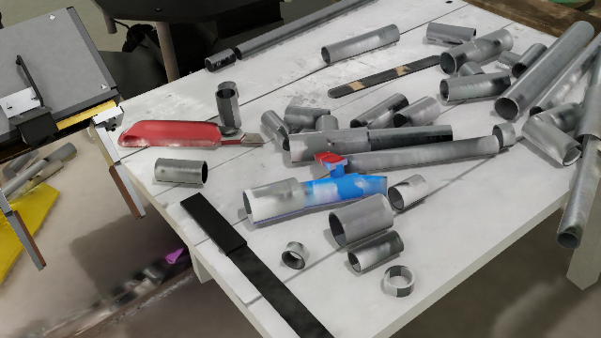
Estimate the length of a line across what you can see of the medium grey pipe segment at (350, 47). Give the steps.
Actual size: about 11.7 cm
Edge pixels: (322, 57), (398, 31)
Apparent size = sqrt((398 - 322)^2 + (57 - 31)^2) = 80 px
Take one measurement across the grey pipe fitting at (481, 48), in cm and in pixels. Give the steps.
Actual size: about 10.6 cm
Edge pixels: (440, 66), (511, 36)
Apparent size = sqrt((511 - 440)^2 + (66 - 36)^2) = 77 px
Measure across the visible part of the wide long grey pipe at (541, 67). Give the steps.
Actual size: about 3.3 cm
Edge pixels: (535, 61), (553, 79)
Apparent size = sqrt((553 - 535)^2 + (79 - 61)^2) = 25 px
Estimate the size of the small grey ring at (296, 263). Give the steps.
Actual size: about 2.3 cm
Edge pixels: (284, 250), (306, 261)
Apparent size = sqrt((306 - 284)^2 + (261 - 250)^2) = 25 px
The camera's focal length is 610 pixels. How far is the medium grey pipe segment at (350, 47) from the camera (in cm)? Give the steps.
Depth = focal length * actual size / apparent size = 610 * 11.7 / 80 = 89.2 cm
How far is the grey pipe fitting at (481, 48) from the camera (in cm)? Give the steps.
Depth = focal length * actual size / apparent size = 610 * 10.6 / 77 = 84.0 cm
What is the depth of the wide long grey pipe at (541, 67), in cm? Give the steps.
Depth = focal length * actual size / apparent size = 610 * 3.3 / 25 = 80.5 cm
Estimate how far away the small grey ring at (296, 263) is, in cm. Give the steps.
Depth = focal length * actual size / apparent size = 610 * 2.3 / 25 = 56.1 cm
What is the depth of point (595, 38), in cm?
82.5
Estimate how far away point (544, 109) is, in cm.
70.7
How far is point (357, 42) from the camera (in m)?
0.852
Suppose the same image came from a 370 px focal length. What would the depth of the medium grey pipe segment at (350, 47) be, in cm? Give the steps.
Depth = focal length * actual size / apparent size = 370 * 11.7 / 80 = 54.1 cm
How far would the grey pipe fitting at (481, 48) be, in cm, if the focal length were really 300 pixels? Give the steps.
Depth = focal length * actual size / apparent size = 300 * 10.6 / 77 = 41.3 cm
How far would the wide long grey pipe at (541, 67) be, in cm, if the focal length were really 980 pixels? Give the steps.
Depth = focal length * actual size / apparent size = 980 * 3.3 / 25 = 129.4 cm
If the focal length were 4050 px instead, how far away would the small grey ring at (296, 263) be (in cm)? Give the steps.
Depth = focal length * actual size / apparent size = 4050 * 2.3 / 25 = 372.6 cm
